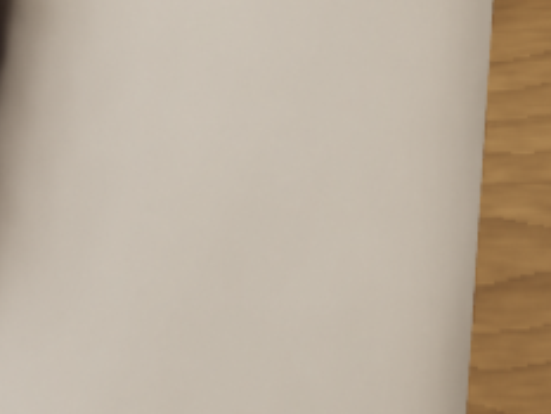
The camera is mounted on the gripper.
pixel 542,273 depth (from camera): 0.197 m
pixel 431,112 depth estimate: 0.229 m
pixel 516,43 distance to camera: 0.212 m
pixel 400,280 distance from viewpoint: 0.219 m
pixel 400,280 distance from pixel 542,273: 0.027 m
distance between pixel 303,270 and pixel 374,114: 0.027 m
